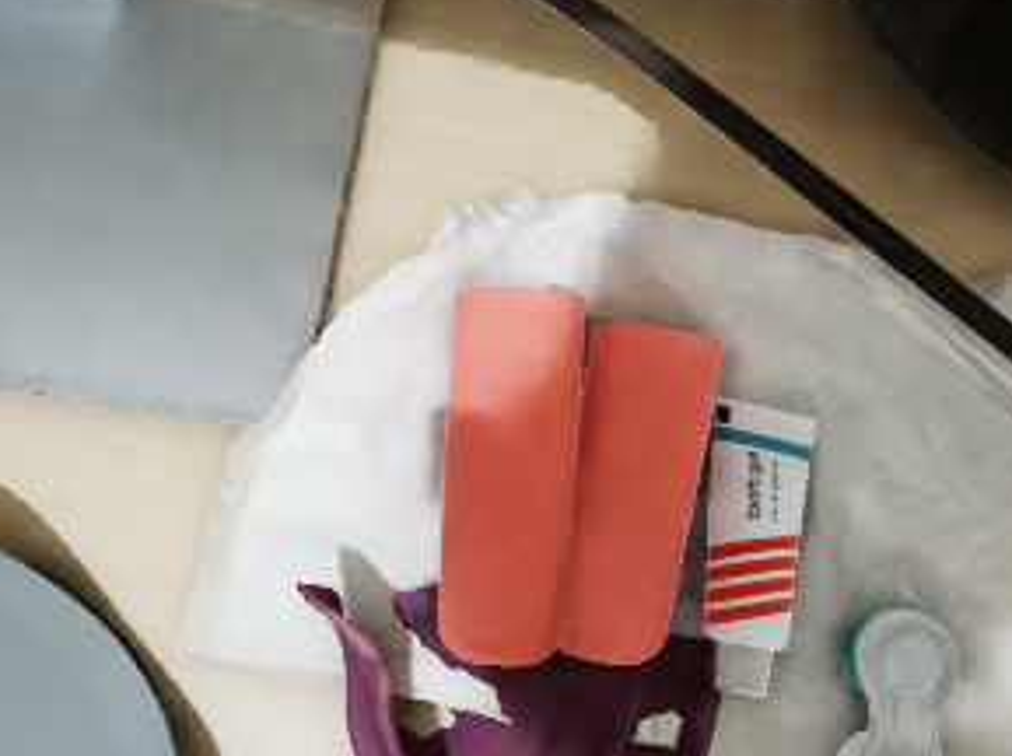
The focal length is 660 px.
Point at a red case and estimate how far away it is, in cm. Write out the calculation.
Pixel: (523, 456)
Edge pixels: (496, 664), (521, 287)
Span in pixels = sqrt((521 - 496)^2 + (664 - 287)^2) = 378 px
Physical span: about 11.2 cm
Distance from the camera = focal length * physical span / span in pixels = 660 * 11.2 / 378 = 19.6 cm
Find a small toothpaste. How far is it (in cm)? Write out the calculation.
Pixel: (754, 561)
Edge pixels: (707, 517), (801, 530)
Span in pixels = sqrt((801 - 707)^2 + (530 - 517)^2) = 95 px
Physical span: about 2.8 cm
Distance from the camera = focal length * physical span / span in pixels = 660 * 2.8 / 95 = 19.5 cm
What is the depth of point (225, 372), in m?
0.211
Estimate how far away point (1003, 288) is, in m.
0.220
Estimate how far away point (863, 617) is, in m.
0.208
